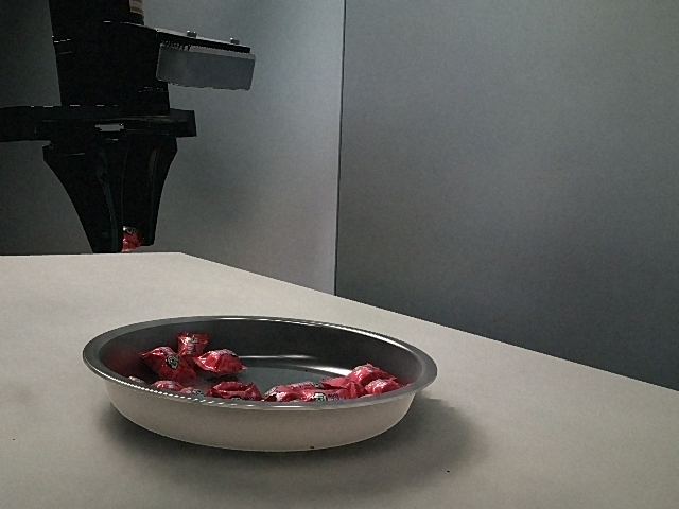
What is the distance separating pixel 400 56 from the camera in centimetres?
126.8

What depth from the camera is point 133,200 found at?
1.723 feet

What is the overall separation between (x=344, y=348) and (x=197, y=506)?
258 mm

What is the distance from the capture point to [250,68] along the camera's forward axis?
0.50 m

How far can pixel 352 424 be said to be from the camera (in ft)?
1.45

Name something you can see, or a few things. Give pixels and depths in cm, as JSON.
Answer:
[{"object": "red candy", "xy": [206, 362], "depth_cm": 57.3}]

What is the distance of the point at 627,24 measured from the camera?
3.159ft

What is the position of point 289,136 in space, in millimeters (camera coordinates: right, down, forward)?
(-96, -226, 1483)

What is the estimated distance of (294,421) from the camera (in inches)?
16.70

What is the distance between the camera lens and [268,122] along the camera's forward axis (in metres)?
1.51

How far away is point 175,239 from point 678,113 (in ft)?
3.58

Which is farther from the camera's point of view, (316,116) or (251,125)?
(251,125)

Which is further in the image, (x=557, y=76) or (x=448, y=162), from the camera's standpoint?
(x=448, y=162)

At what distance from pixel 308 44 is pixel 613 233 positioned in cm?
70.9

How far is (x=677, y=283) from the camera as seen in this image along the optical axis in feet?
3.05

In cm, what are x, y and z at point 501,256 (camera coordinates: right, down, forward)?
(23.6, 0.2, 112.9)

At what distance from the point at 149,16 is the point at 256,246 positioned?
0.58m

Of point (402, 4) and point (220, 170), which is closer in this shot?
point (402, 4)
